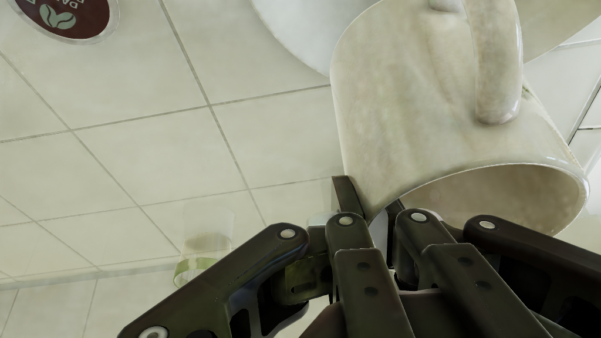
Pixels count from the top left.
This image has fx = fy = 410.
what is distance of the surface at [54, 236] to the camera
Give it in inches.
Looking through the camera, the surface at [54, 236] is about 17.2 inches away.

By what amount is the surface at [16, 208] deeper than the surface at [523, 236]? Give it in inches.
Compared with the surface at [523, 236], the surface at [16, 208] is farther from the lens by 11.0 inches.

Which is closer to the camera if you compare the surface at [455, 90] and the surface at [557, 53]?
Looking at the surface at [455, 90] and the surface at [557, 53], what sits nearer the lens is the surface at [455, 90].

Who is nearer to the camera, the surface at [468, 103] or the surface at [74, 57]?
From the camera's viewpoint, the closer of the surface at [468, 103] and the surface at [74, 57] is the surface at [468, 103].

